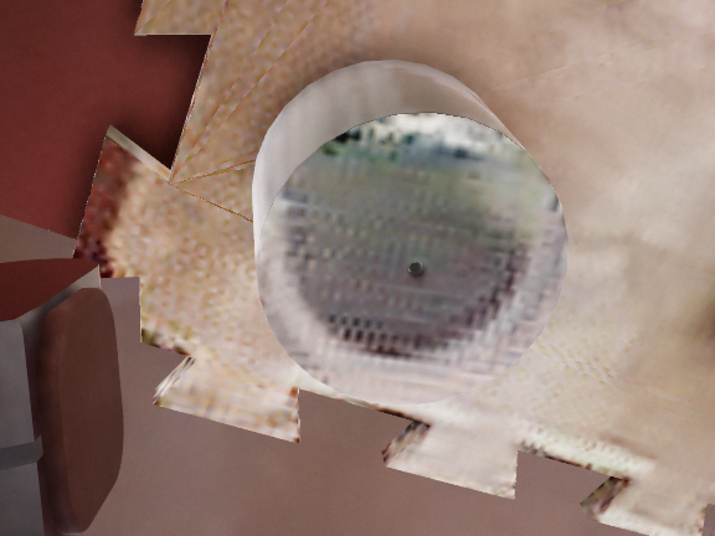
**Question:** Give me the range from the camera to the grey ribbed disc at (402, 240). Use cm.
**Answer:** Around 20.4cm.

**Question:** What is the true 3D distance from the grey ribbed disc at (402, 240) to pixel (252, 251)? Use cm.
**Answer:** Around 6.3cm.

**Question:** what is distance of pixel (214, 355) to the camera
Use cm.
**Answer:** Around 26.6cm.

**Question:** What is the distance between the camera and pixel (428, 236)? Use cm.
**Answer:** Around 20.4cm.

**Question:** Which is nearer to us in this shot, pixel (458, 437) or pixel (341, 365)?
**Answer:** Pixel (341, 365).

**Question:** Which one's further back, pixel (305, 354) or pixel (252, 251)?
**Answer:** Pixel (252, 251).

